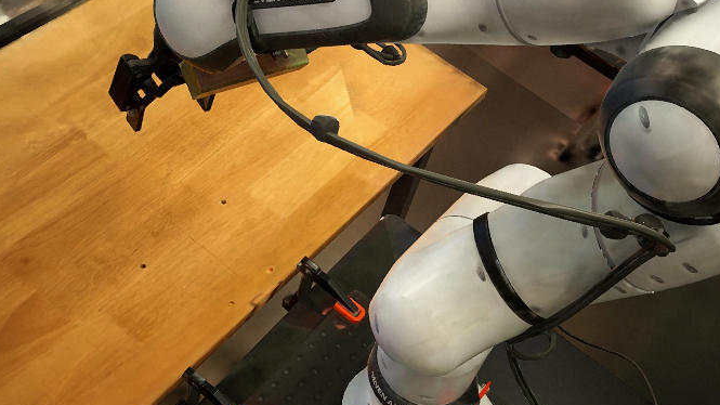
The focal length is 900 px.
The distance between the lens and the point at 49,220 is 4.1 ft.
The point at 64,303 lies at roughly 3.8 ft from the camera.
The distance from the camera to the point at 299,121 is 1.9 ft.
